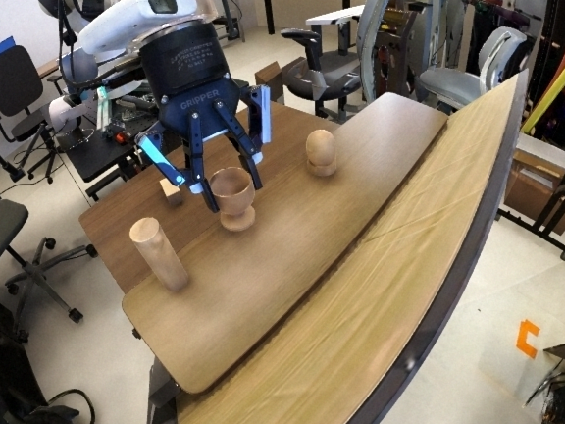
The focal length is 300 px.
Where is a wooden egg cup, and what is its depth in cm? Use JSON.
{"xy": [237, 198], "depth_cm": 29.5}
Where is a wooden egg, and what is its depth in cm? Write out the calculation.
Pixel: (321, 140)
Opposite edges: (321, 129), (321, 165)
Apparent size = 165 - 129 = 36 px
Actual size ~ 4.8 cm
Depth = focal length * actual size / apparent size = 300 * 4.8 / 36 = 40.0 cm
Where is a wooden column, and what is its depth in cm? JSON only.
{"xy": [164, 256], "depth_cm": 27.1}
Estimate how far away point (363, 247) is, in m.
0.316
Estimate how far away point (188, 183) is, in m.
0.281
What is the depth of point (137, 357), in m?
1.067
